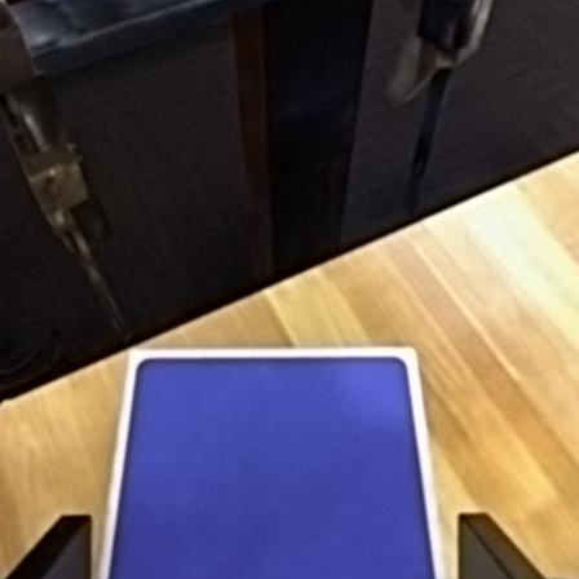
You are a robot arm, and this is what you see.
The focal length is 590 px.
pixel x=367, y=135 to pixel x=407, y=361 depth separation: 112 cm
pixel x=299, y=502 distance to camera: 13 cm
depth at pixel x=362, y=482: 13 cm
pixel x=385, y=340 distance from viewpoint: 22 cm
